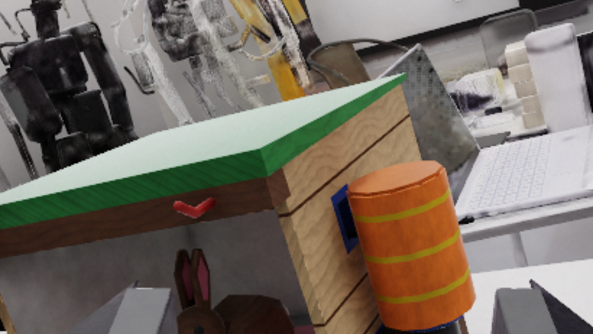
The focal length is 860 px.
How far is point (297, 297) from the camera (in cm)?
58.0
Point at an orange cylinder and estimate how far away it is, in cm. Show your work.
Location: (402, 194)
Edges: (392, 166), (432, 327)
Size in pixels = √((432 − 392)² + (327 − 166)²) = 166 px
Actual size ≈ 7.8 cm
Distance = focal length × actual size / size in pixels = 860 × 7.8 / 166 = 40.4 cm
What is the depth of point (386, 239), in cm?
38.4
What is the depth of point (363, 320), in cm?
41.0
